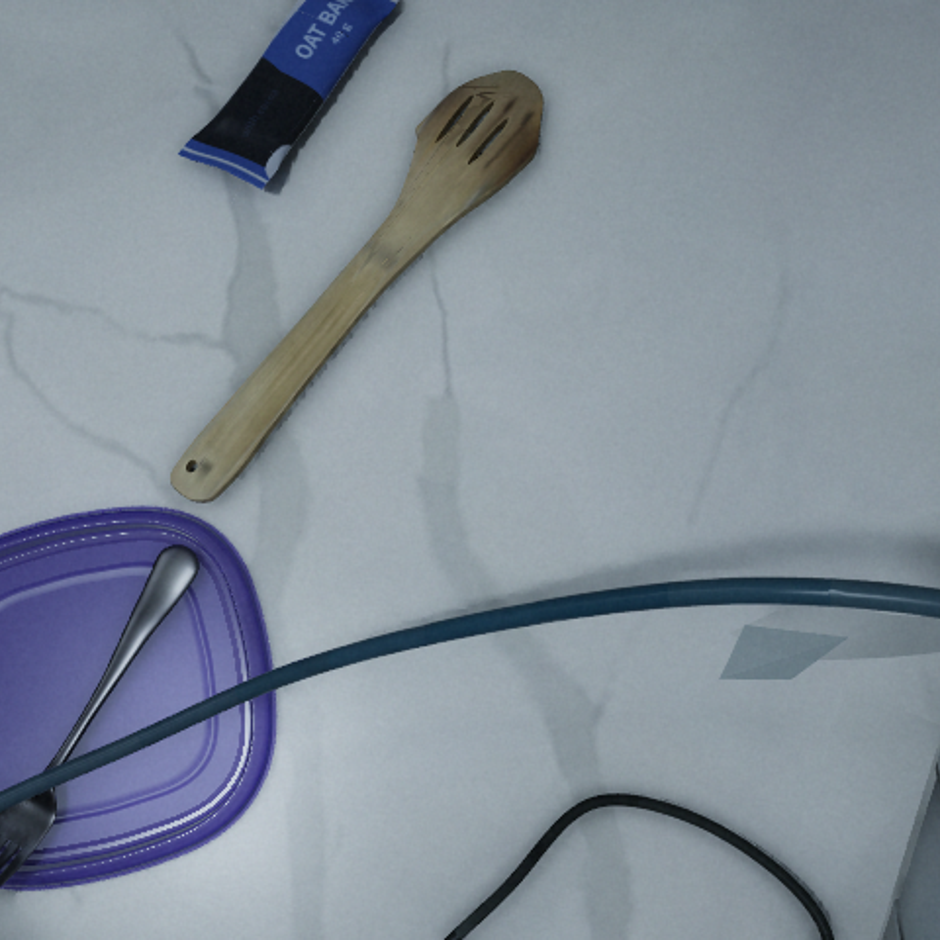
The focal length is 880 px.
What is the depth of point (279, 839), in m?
0.42
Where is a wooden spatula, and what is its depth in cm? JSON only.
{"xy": [335, 312], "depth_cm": 46.8}
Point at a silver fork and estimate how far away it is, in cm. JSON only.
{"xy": [28, 813], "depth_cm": 41.2}
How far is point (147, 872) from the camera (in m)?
0.41
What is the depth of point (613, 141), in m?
0.51
